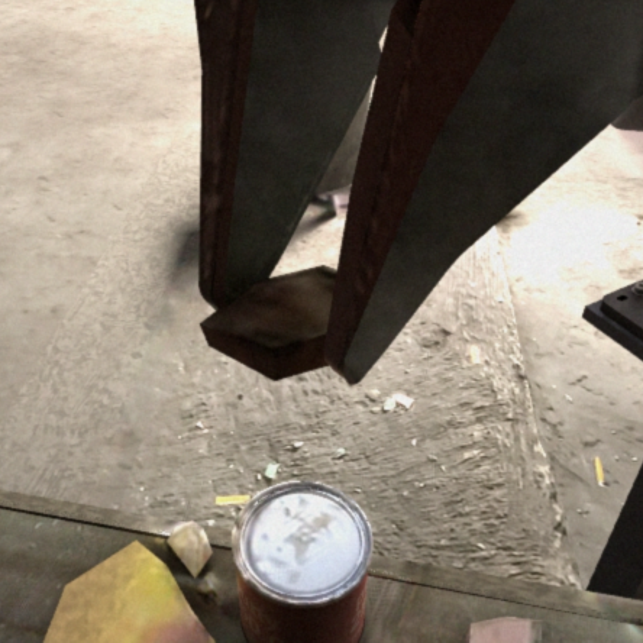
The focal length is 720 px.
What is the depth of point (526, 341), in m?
1.75
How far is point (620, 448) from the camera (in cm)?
149.1
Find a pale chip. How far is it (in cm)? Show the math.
Location: (194, 540)
Endpoints: (176, 558), (206, 536)
Size in the image = √((206 − 176)² + (558 − 536)²) = 37 px
Real size ≈ 2.2 cm
Depth = focal length × real size ÷ size in the image = 720 × 2.2 ÷ 37 = 42.8 cm
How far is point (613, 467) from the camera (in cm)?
144.5
